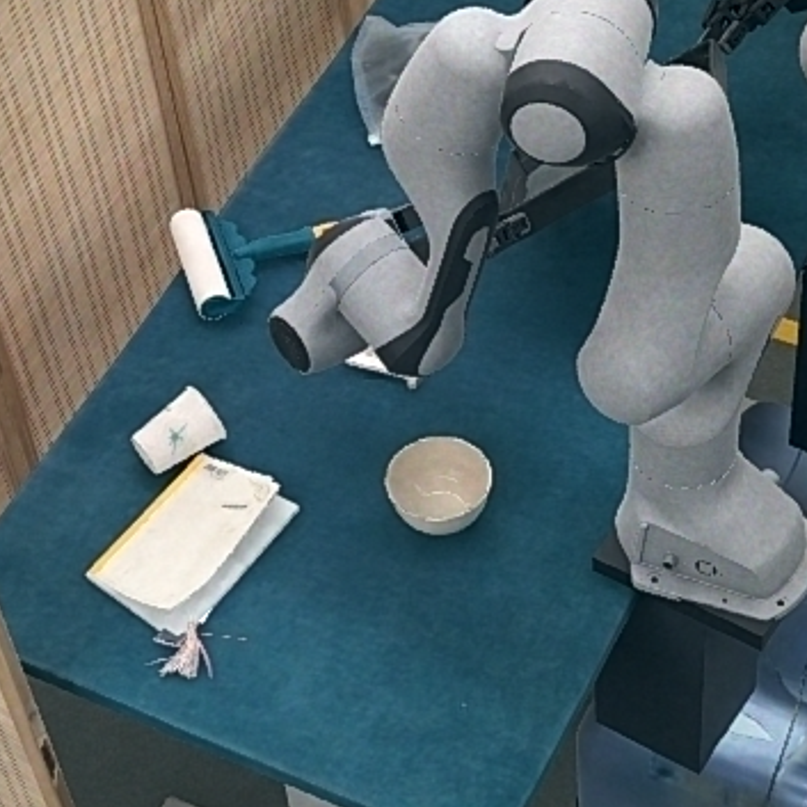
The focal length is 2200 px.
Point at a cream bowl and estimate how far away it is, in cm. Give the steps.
Position in the image: (442, 476)
Opposite edges: (386, 485), (490, 485)
Size in the image = 490 − 386 = 104 px
True size ≈ 11.6 cm
Depth = focal length × true size ÷ size in the image = 2200 × 11.6 ÷ 104 = 245.4 cm
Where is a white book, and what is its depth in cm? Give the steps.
Position in the image: (179, 536)
Opposite edges: (149, 623), (278, 488)
Size in the image = √((278 − 149)² + (623 − 488)²) = 187 px
True size ≈ 21.8 cm
Depth = focal length × true size ÷ size in the image = 2200 × 21.8 ÷ 187 = 256.5 cm
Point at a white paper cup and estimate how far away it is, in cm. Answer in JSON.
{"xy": [184, 428], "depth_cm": 255.2}
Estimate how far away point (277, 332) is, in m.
2.308
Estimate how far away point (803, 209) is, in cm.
271.8
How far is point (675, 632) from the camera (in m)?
2.425
